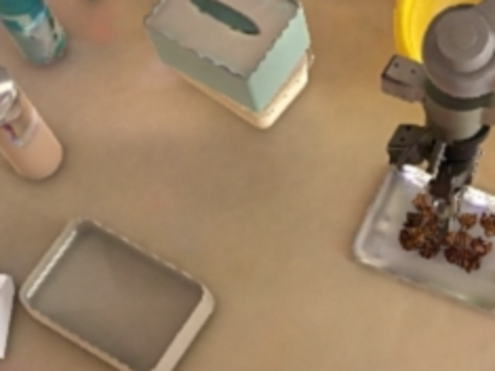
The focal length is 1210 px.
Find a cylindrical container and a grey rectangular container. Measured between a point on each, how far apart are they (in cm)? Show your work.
Cylindrical container: pixel (15, 144), depth ≈ 150.9 cm
Grey rectangular container: pixel (125, 281), depth ≈ 154.0 cm
Difference across the image ≈ 21.4 cm
Depth difference = 154.0 − 150.9 = 3.1 cm
Distance = √(difference across the image² + depth difference²) = √(21.4² + 3.1²) = 21.6 cm
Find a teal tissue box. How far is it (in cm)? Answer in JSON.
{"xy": [239, 85], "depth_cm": 148.3}
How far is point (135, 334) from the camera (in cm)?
151.3
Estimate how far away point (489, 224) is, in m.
1.525
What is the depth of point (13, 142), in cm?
150.3
